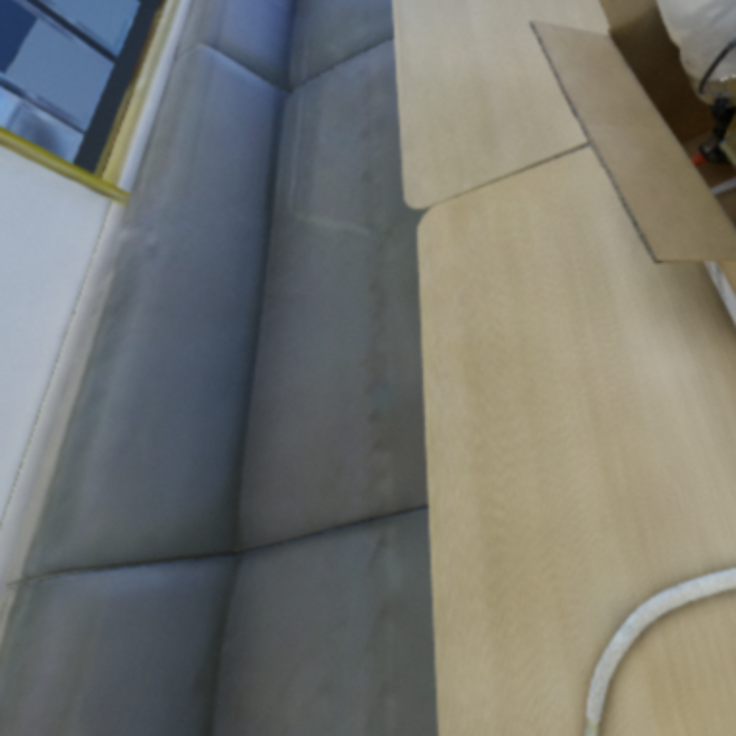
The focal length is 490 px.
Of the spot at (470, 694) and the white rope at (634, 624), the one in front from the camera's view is the white rope at (634, 624).
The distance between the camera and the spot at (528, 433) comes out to 66.7 centimeters.
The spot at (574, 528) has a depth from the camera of 60.4 centimeters.
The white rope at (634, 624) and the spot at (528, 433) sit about 23.6 centimeters from each other.
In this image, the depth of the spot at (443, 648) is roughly 68.8 centimeters.
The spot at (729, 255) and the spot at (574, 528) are 40.8 centimeters apart.
